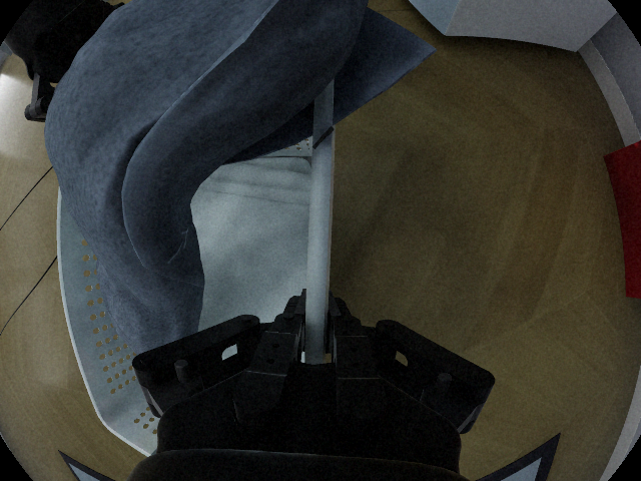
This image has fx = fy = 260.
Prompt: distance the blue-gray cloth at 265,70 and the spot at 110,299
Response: The vector from the blue-gray cloth at 265,70 to the spot at 110,299 has a length of 166mm.

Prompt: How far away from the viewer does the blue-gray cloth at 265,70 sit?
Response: The distance from the camera to the blue-gray cloth at 265,70 is 61mm.

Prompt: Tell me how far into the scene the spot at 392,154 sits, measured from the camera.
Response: Relative to the camera, the spot at 392,154 sits at a depth of 431mm.

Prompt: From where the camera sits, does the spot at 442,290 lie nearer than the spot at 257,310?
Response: no

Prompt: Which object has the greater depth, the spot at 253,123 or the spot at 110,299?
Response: Seen from the camera, of the spot at 253,123 and the spot at 110,299 the further one is the spot at 110,299.

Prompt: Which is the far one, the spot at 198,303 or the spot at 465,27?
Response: Comparing how far the spot at 198,303 and the spot at 465,27 are from the camera, the farther is the spot at 465,27.

